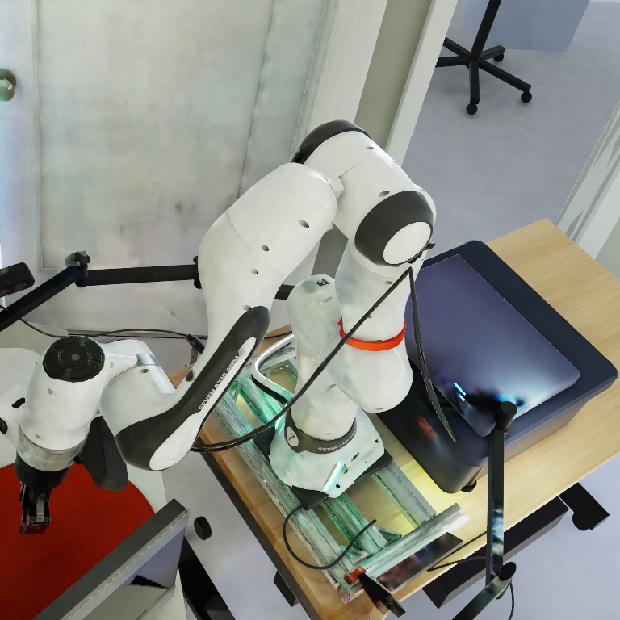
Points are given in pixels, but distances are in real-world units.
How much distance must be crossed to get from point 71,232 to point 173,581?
4.263 feet

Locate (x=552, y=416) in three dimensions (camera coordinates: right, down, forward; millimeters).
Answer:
(454, 199, 1636)

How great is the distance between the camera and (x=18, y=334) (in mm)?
2108

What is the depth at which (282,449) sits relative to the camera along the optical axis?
1.547 metres

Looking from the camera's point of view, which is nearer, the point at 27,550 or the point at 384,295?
the point at 384,295

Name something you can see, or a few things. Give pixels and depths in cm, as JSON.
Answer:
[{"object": "microwave", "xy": [144, 567], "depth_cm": 122.6}]

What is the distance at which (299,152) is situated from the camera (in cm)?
109.6

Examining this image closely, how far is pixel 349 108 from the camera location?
214.0cm

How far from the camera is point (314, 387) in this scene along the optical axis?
1.415 m

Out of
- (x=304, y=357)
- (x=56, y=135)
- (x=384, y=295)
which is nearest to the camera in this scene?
(x=384, y=295)

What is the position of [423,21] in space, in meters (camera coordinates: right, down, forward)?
(0.263, -0.670, 2.029)

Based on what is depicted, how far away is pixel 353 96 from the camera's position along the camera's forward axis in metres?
2.116

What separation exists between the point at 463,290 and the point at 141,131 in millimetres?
951

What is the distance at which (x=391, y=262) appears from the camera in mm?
1070

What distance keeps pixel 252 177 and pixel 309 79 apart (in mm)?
329

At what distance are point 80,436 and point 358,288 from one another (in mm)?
423

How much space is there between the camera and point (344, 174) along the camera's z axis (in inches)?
41.94

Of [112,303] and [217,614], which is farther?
[112,303]
